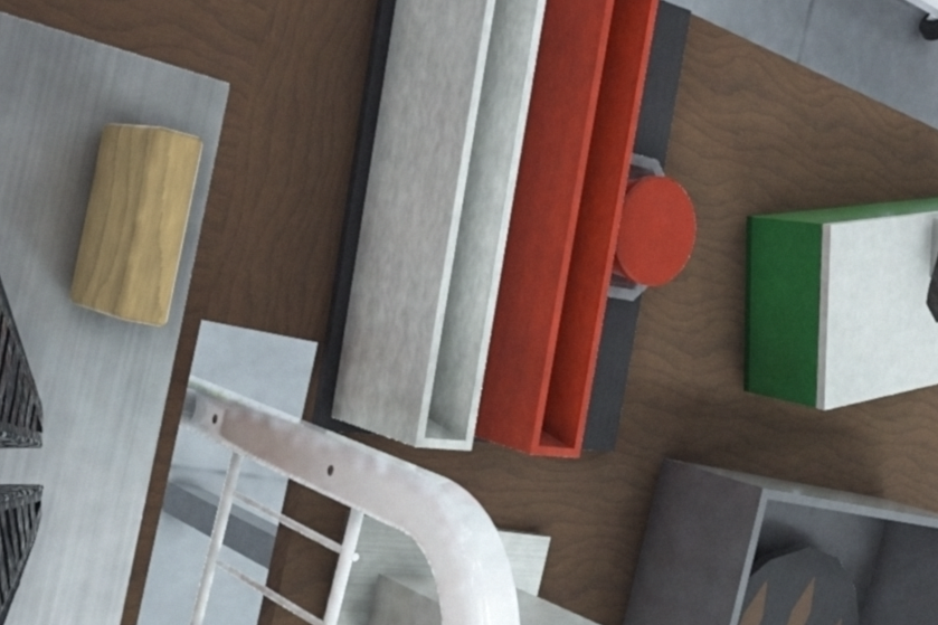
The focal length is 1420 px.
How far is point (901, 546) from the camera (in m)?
0.68
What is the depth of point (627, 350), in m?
0.56
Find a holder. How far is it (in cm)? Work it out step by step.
Position in the image: (505, 223)
Opposite edges: (352, 161), (622, 203)
Apparent span = sqrt((622 - 352)^2 + (203 - 161)^2) = 273 px
Physical span: about 9.1 cm
Distance = focal length * physical span / apparent span = 1420 * 9.1 / 273 = 47.3 cm
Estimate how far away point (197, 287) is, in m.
0.45
